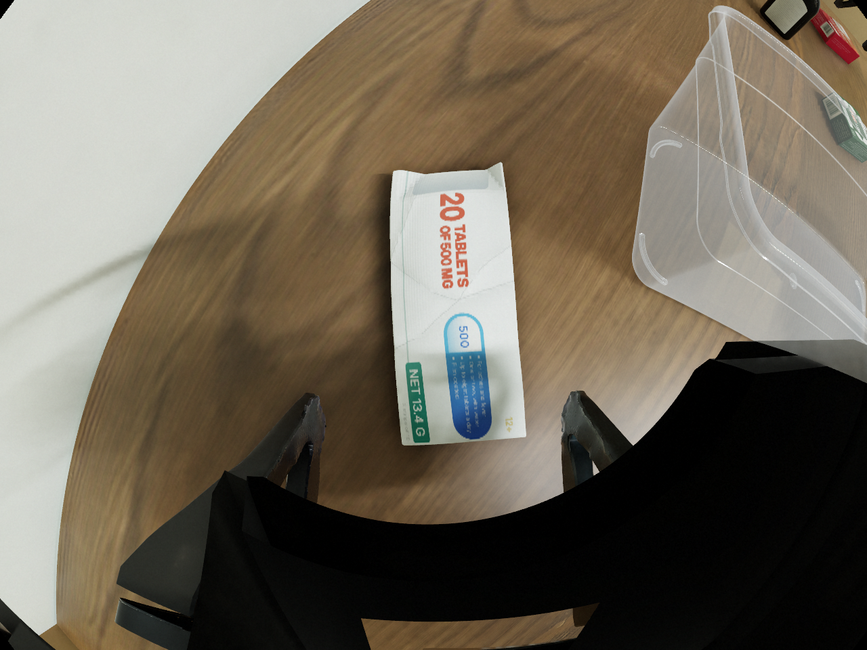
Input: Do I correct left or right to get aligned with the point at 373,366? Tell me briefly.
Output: Confirmed: left.
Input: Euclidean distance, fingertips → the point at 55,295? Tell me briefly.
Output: I'd put it at 21.4 cm.
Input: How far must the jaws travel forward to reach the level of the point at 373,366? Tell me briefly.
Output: 4.7 cm or so.
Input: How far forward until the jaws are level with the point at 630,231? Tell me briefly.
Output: That'd be 9.6 cm.
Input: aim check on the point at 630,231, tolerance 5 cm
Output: no
